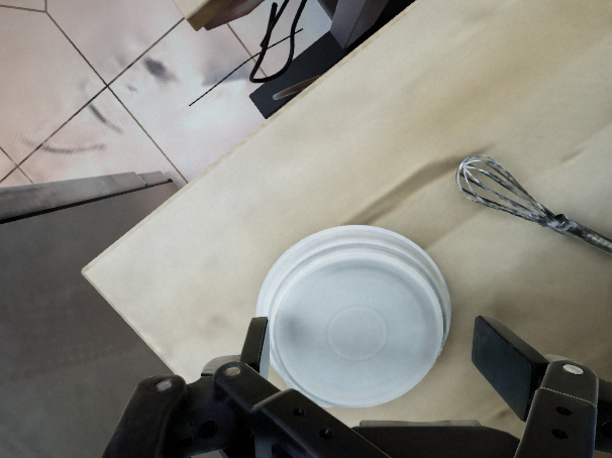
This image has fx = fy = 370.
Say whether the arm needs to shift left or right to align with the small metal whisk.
right
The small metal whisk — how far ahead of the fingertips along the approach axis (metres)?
0.013
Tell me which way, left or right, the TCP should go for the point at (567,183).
right
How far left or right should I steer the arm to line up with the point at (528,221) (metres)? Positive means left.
-0.078
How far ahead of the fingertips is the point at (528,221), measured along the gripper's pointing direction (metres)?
0.018
